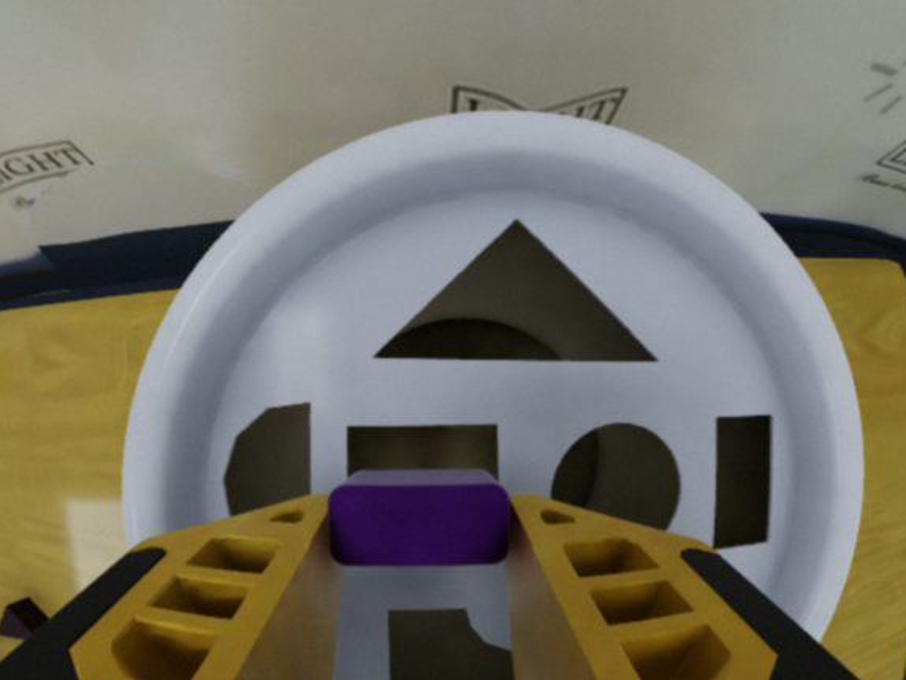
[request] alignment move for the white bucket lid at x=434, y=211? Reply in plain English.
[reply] You'd go 0.3 centimetres right and 4.3 centimetres up.
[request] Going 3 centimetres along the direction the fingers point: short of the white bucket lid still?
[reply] Yes
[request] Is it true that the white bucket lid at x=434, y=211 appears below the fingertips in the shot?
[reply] No.
